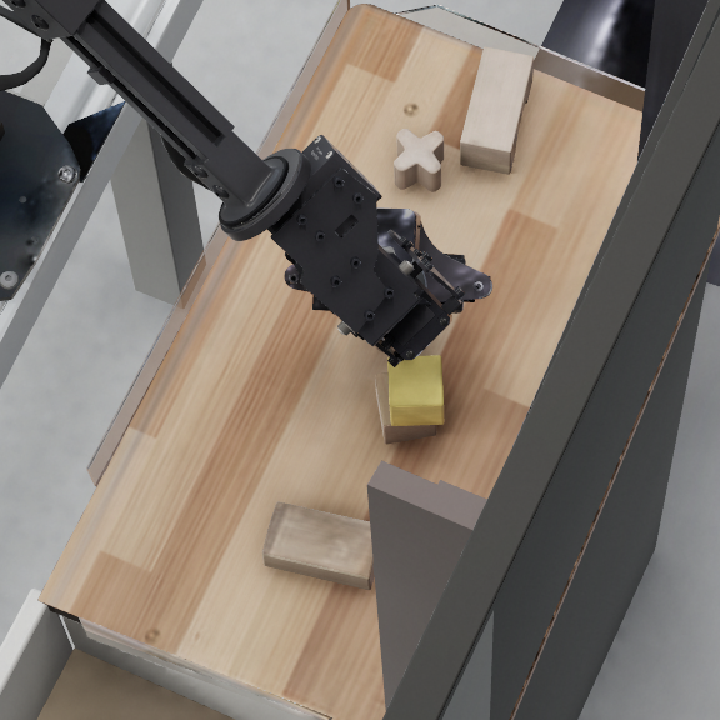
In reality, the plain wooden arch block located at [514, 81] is 0.03m wide.
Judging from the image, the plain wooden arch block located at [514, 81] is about 0.07m long.
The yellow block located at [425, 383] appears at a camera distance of 1.54m.
